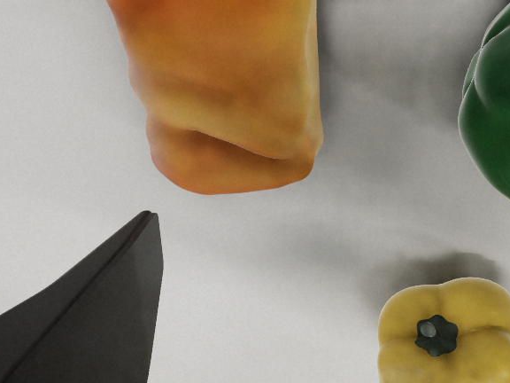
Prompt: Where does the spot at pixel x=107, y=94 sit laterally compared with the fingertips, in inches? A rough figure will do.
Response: The sideways correction needed to align the end effector with the spot at pixel x=107, y=94 is 4 in to the left.

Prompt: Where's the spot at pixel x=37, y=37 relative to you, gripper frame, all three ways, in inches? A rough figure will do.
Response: My fingers reach the spot at pixel x=37, y=37 once I move 4 in to the left, 1 in up and 4 in forward.

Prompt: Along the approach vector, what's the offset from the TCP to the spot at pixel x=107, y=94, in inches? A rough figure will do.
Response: The approach depth from the fingertips to the spot at pixel x=107, y=94 is about 5 in.

